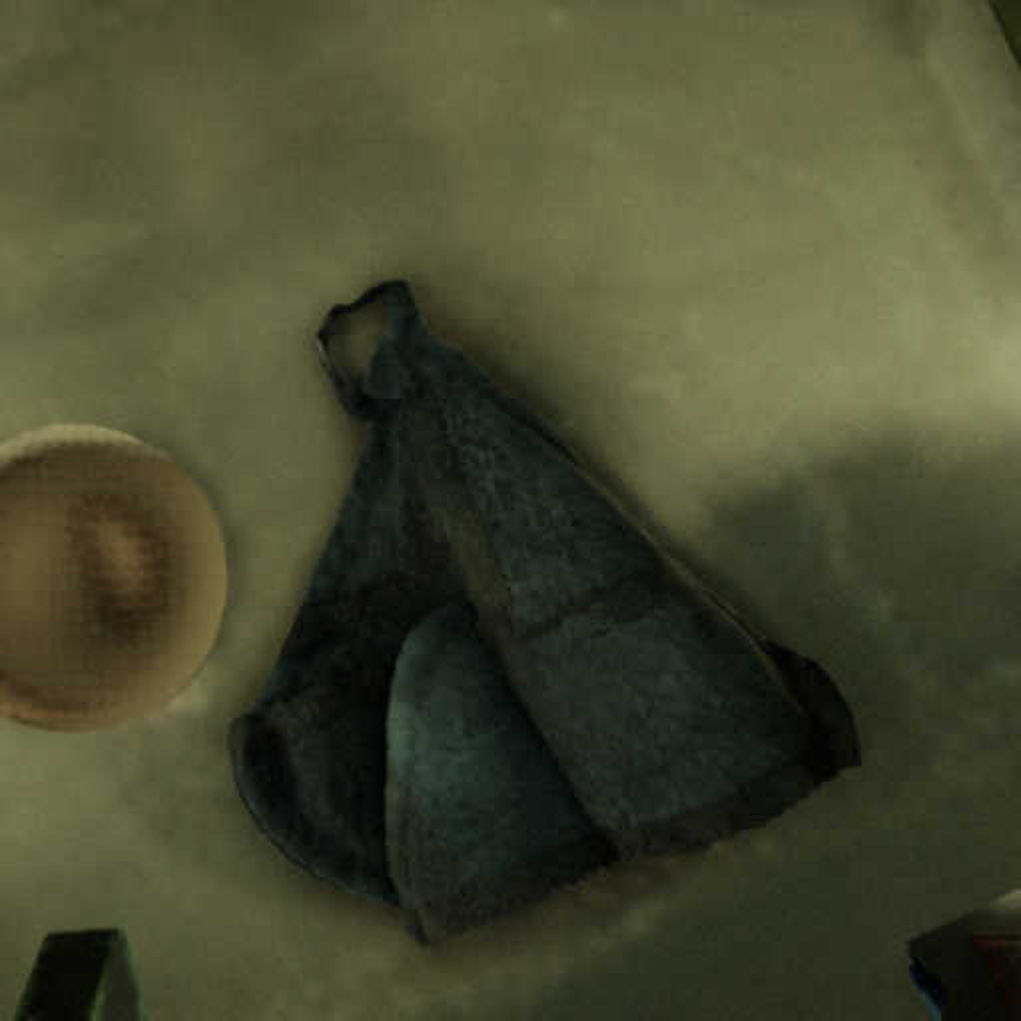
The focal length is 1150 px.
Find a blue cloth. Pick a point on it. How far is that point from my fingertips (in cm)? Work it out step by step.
Where the fingertips would meet: pixel (539, 899), depth: about 13.4 cm
Blue cloth: pixel (427, 710), depth: about 37.8 cm
Forward = object depth - fingertip depth = 37.8 - 13.4 = 24.4 cm
Right of the fingertips: about -3.1 cm
Down from the fingertips: about 2.1 cm
Distance = sqrt(forward^2 + right^2 + down^2) = sqrt(24.4^2 + (-3.1)^2 + 2.1^2) = 24.7 cm
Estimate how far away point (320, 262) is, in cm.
41.0
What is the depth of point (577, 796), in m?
0.370
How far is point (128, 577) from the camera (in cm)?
40.9
